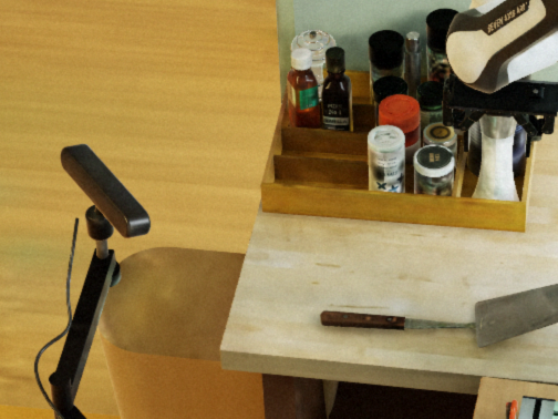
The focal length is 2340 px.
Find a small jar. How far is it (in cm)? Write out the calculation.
Pixel: (445, 183)
Opposite edges: (414, 181), (452, 181)
Size in the image = 452 - 414 = 38 px
True size ≈ 5.2 cm
Distance = focal length · true size / size in the image = 2340 · 5.2 / 38 = 320.2 cm
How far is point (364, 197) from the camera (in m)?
3.15
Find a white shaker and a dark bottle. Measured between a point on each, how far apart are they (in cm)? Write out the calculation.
White shaker: at (389, 166), depth ≈ 312.8 cm
Dark bottle: at (342, 119), depth ≈ 326.2 cm
Gap across the image ≈ 8.5 cm
Depth gap = 326.2 - 312.8 = 13.4 cm
Total distance = √(gap across the image² + depth gap²) = √(8.5² + 13.4²) = 15.9 cm
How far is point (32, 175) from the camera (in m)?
4.69
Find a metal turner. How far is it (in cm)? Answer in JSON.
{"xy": [538, 314], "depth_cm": 295.9}
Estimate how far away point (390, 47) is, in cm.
324.3
